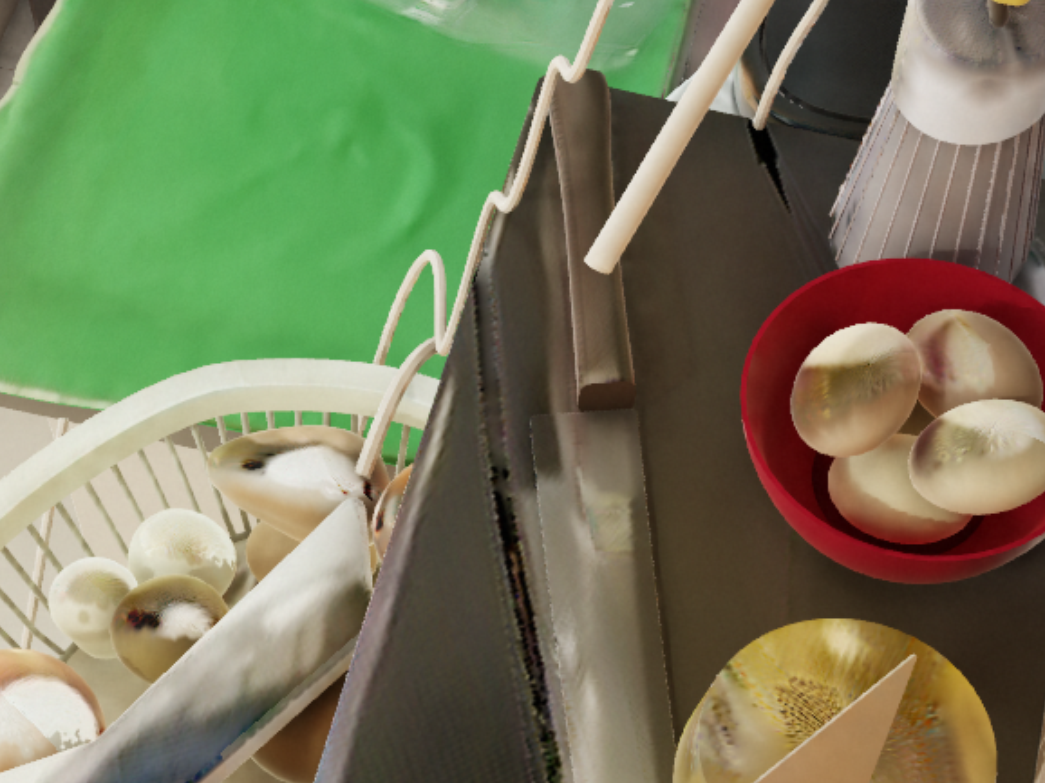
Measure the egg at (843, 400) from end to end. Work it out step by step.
Real size ≈ 5.1 cm
Opposite edges: (804, 440), (907, 338)
Apparent size = √((907 - 804)² + (440 - 338)²) = 145 px
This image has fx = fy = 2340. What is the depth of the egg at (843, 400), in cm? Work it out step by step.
Depth = focal length × real size / apparent size = 2340 × 5.1 / 145 = 82.3 cm
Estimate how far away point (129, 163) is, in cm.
128.1
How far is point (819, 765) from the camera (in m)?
0.651
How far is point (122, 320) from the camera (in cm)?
121.6
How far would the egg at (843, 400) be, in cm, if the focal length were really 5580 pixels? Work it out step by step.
Depth = focal length × real size / apparent size = 5580 × 5.1 / 145 = 196.3 cm
